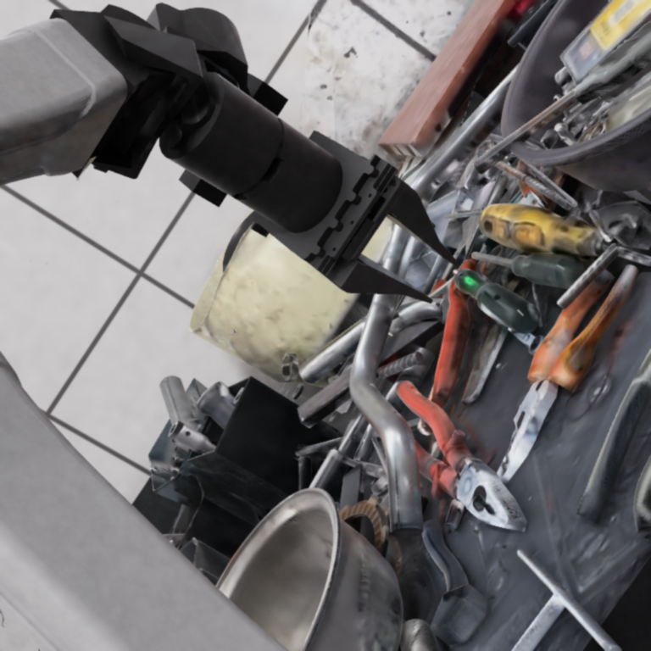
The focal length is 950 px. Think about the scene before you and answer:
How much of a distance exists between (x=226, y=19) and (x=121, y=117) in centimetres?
13.9

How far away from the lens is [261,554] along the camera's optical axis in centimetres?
65.5

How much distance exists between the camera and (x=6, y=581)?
28.3 centimetres

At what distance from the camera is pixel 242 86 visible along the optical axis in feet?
1.96

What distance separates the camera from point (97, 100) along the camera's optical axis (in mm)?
460

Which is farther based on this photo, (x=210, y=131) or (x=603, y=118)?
(x=603, y=118)

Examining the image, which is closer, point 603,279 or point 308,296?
point 603,279

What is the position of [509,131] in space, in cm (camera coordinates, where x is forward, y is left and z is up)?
(65.8, -12.7, 13.5)

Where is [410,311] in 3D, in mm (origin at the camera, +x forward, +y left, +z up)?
(816, -73, 12)

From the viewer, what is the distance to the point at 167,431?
3.354 ft

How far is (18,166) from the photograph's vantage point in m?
0.44

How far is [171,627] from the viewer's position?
29.7 centimetres

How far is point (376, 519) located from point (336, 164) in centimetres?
24.6

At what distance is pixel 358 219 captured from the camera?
58.5cm

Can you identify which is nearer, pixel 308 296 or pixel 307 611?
pixel 307 611

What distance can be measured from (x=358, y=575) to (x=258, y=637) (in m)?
0.24

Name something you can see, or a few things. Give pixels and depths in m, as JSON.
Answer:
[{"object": "green screwdriver", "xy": [520, 322], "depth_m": 0.669}, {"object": "red handled pliers", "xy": [457, 459], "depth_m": 0.614}, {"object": "reddish brown rectangular slab", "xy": [406, 139], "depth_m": 0.998}, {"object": "orange needle nose pliers", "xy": [553, 364], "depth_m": 0.608}, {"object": "chrome handlebar", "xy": [375, 334], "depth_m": 0.805}]

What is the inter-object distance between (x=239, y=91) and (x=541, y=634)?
0.34m
